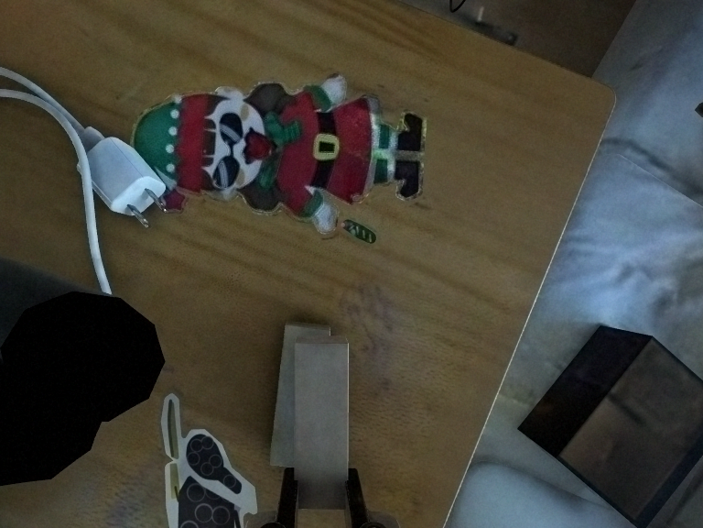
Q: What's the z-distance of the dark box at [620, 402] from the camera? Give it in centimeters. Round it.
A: 72
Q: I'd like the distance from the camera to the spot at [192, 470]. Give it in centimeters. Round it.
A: 19
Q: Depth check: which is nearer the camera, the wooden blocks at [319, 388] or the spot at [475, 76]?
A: wooden blocks at [319, 388]
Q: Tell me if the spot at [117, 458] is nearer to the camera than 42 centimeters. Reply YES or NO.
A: YES
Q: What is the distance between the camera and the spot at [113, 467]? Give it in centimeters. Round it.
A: 18
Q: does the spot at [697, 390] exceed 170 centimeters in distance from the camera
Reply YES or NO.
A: NO
